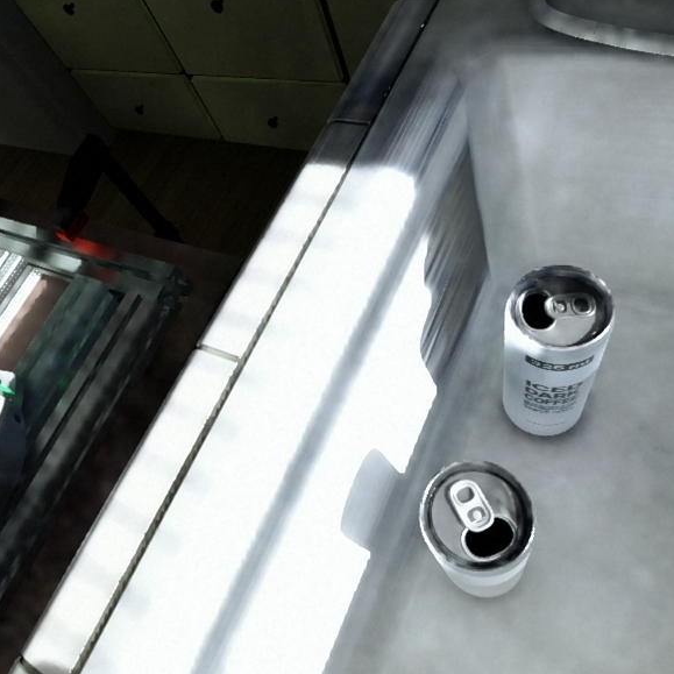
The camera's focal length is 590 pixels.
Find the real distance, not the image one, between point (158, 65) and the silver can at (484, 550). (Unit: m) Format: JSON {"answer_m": 1.532}
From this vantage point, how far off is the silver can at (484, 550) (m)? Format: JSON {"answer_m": 0.305}
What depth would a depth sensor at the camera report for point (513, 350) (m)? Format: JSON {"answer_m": 0.357}
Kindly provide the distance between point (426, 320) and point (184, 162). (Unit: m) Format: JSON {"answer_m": 1.650}
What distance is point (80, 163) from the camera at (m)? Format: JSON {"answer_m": 0.576}
